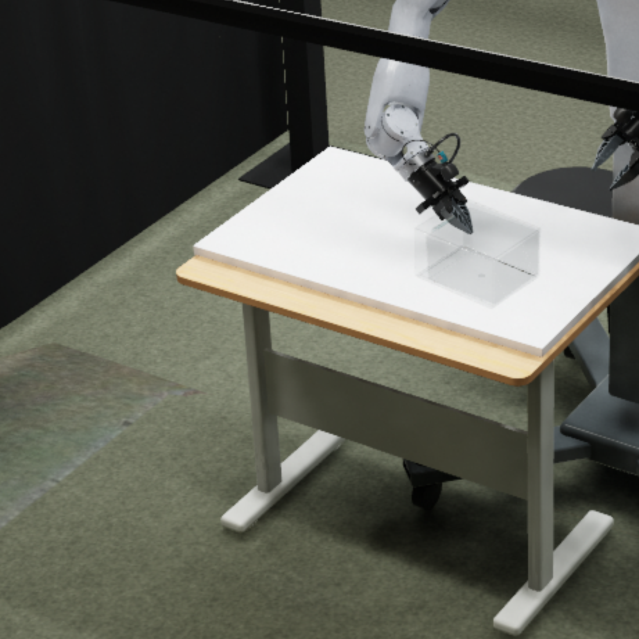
Prompt: the depth at the spot at pixel (236, 319)? (in feet)
Response: About 17.5 ft.

Prompt: Distance, the clear plastic box located at (483, 275) to the spot at pixel (255, 275)? (in feet)
Response: About 1.6 ft.

Prompt: So how far away from us is the clear plastic box located at (483, 275) in this picture? (in feet)
Response: About 13.0 ft.

